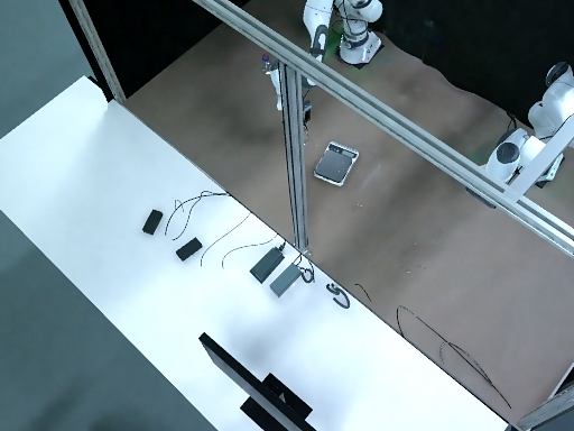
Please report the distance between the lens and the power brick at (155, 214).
Around 279 centimeters.
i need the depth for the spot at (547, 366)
Around 243 centimeters.
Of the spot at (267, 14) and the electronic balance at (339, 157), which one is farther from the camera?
The spot at (267, 14).
